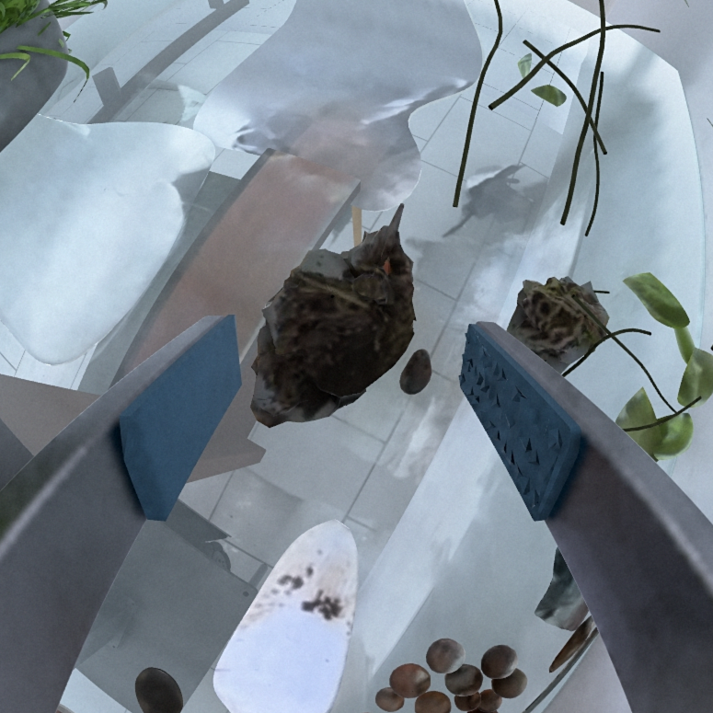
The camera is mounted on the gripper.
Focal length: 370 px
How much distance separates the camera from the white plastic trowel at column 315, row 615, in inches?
It's 6.3 inches away.
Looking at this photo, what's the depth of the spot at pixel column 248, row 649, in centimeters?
The spot at pixel column 248, row 649 sits about 15.2 centimeters away.
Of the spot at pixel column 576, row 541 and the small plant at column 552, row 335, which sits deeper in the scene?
That's the small plant at column 552, row 335.
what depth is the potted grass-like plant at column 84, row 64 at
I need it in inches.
That's 8.6 inches.
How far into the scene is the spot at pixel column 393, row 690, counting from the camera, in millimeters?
I'd estimate 140 millimeters.
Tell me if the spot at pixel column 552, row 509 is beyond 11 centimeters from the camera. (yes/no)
no
